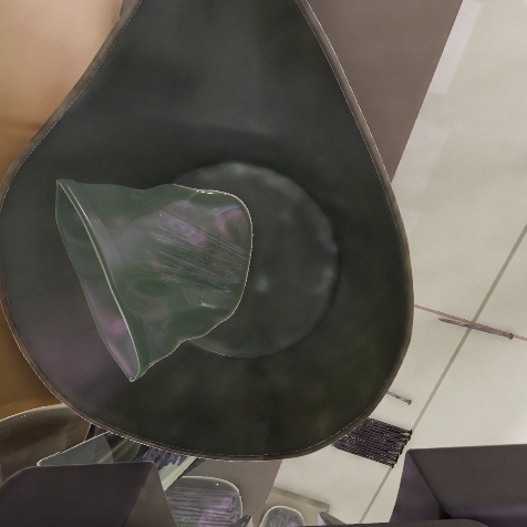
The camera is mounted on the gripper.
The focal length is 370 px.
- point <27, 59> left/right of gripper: Left
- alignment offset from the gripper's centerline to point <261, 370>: Left 13 millimeters, then down 34 millimeters
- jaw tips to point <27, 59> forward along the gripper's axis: 125 millimeters
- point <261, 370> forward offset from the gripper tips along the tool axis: 173 millimeters
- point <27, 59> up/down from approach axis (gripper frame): Up 190 millimeters
